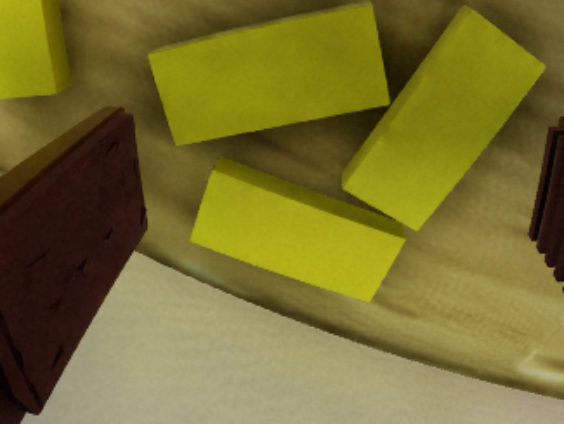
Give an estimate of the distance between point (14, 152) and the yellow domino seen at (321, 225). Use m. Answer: 0.081 m.
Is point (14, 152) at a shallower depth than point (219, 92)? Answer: Nope.
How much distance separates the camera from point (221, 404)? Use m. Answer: 0.100 m.
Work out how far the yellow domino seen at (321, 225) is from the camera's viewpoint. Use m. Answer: 0.109 m.
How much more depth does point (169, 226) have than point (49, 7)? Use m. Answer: 0.030 m.
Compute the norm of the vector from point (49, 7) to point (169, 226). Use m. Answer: 0.059 m.
